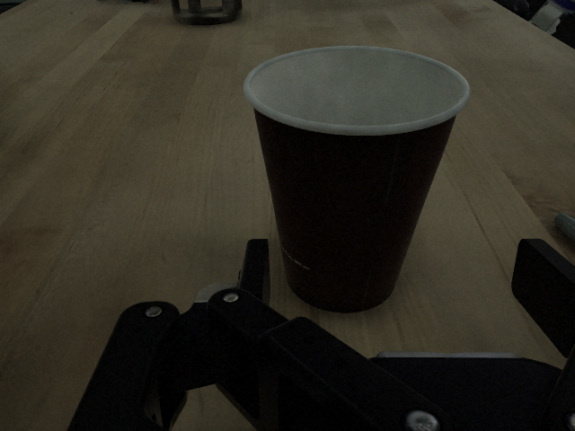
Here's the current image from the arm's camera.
Tell me the distance between the camera and the point at (172, 102). I need it in mm. Answer in a sentence.
Seen from the camera, the point at (172, 102) lies at a depth of 437 millimeters.
In this picture, the point at (66, 130) is left of the gripper or right? Answer in a sentence.
In the photo, the point at (66, 130) is found to the left of the gripper.
Where does the point at (172, 102) sit, left or right, with respect to the gripper? Answer in a sentence.
To reach the point at (172, 102), the hand has to go left.
How far is the point at (517, 224) from my fingertips in mm? Answer in a sentence.
Measured from the fingertips, the point at (517, 224) is 150 millimeters away.
How far is the point at (172, 102) displaced vertically from the end effector's aim, in the end effector frame in mm? Answer in a sentence.
Seen from the wrist camera, the point at (172, 102) sits off the gripper axis vertically, at 16 millimeters up.
